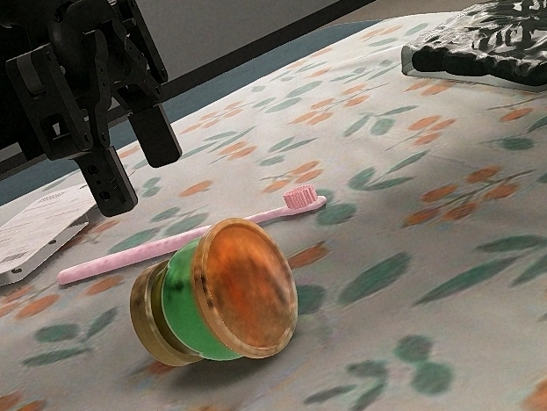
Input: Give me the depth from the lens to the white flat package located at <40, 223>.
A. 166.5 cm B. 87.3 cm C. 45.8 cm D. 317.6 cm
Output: B. 87.3 cm
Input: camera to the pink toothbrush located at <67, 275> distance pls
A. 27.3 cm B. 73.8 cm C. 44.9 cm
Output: B. 73.8 cm
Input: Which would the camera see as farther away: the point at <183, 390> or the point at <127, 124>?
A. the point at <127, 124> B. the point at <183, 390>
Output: A. the point at <127, 124>
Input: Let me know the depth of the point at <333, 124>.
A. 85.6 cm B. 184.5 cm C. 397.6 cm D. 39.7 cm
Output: A. 85.6 cm
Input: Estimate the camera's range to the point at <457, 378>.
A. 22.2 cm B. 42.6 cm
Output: B. 42.6 cm
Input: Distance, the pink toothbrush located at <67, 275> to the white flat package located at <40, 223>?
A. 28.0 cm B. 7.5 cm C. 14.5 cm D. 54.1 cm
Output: C. 14.5 cm
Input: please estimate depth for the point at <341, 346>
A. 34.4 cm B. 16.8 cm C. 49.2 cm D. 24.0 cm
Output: C. 49.2 cm
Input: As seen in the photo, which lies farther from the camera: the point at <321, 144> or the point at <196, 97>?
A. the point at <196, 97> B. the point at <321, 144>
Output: A. the point at <196, 97>
